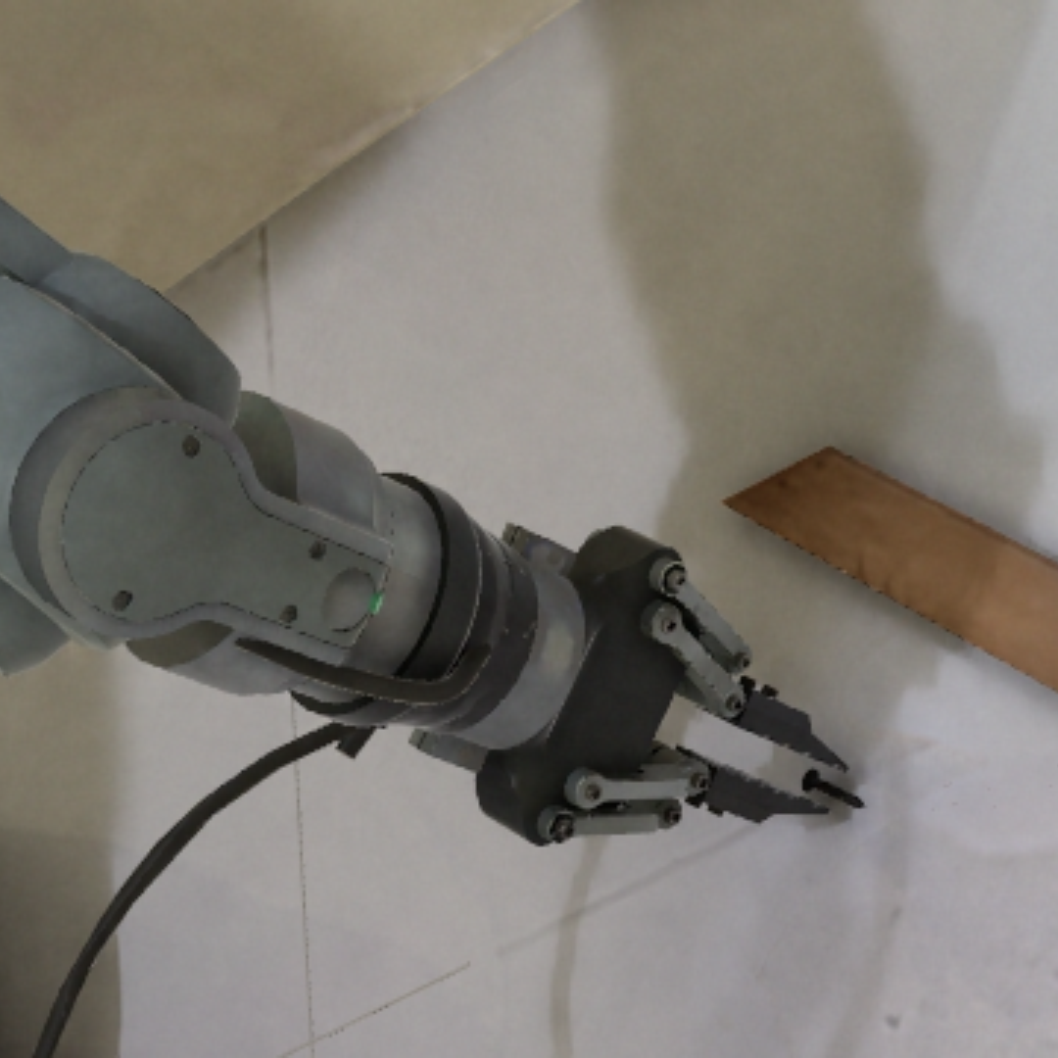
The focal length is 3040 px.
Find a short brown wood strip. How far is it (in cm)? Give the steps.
Pixel: (915, 530)
Endpoints: (918, 613), (968, 517)
Size in pixels = sqrt((968 - 918)**2 + (613 - 517)**2) = 108 px
True size ~ 3.3 cm
Depth = focal length * true size / size in pixels = 3040 * 3.3 / 108 = 92.9 cm
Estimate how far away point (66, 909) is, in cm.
121.3
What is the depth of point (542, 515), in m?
1.092
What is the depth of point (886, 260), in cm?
101.3
